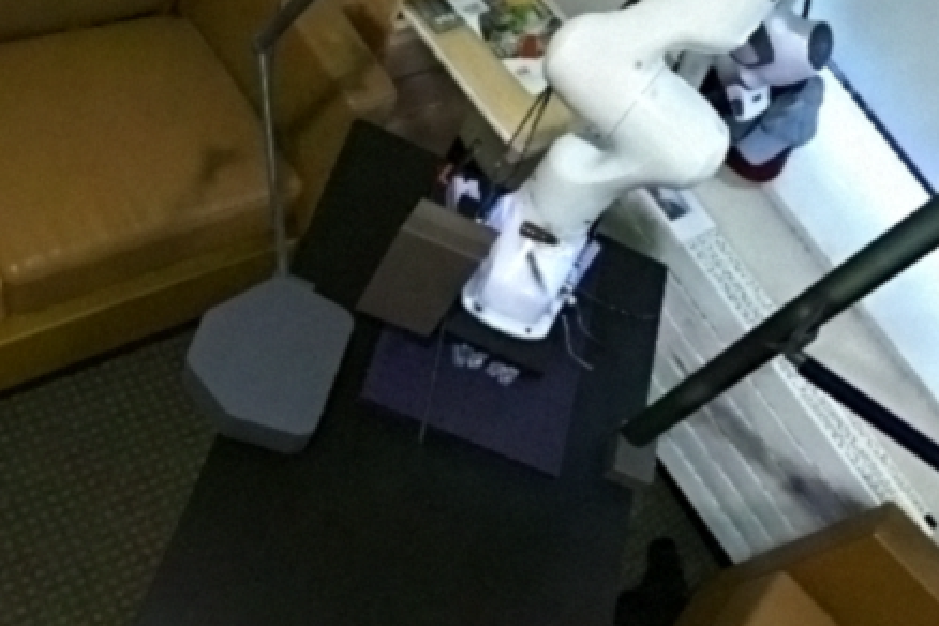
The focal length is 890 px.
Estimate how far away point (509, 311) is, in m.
1.285
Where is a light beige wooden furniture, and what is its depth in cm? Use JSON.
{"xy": [472, 65], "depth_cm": 167.9}
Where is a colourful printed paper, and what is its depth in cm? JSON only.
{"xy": [528, 41], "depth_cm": 176.0}
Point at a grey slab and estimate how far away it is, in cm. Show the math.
Pixel: (247, 391)
Edge pixels: (234, 439), (292, 281)
Size in pixels = √((292 - 234)² + (439 - 281)²) = 168 px
Physical size ≈ 22.2 cm
Depth = focal length × physical size / size in pixels = 890 × 22.2 / 168 = 117.6 cm
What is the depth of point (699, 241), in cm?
185.3
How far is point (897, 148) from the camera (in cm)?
187.3
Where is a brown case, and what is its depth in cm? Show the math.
Pixel: (421, 279)
Edge pixels: (390, 248), (460, 290)
Size in pixels = √((460 - 390)² + (290 - 248)²) = 82 px
Physical size ≈ 10.3 cm
Depth = focal length × physical size / size in pixels = 890 × 10.3 / 82 = 111.8 cm
